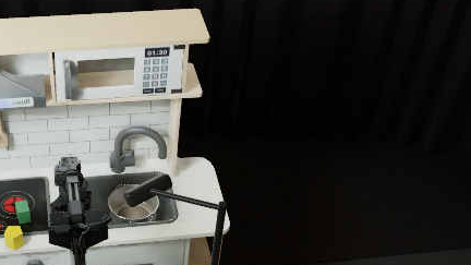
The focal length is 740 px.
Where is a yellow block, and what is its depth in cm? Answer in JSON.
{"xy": [10, 236], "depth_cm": 161.8}
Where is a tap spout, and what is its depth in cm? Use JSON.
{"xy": [156, 135], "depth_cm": 173.3}
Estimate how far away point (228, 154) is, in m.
2.74
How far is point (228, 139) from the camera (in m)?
2.80
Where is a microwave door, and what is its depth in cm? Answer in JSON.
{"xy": [82, 71], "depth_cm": 154.9}
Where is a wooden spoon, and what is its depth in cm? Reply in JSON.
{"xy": [0, 137], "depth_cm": 172.6}
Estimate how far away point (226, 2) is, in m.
2.45
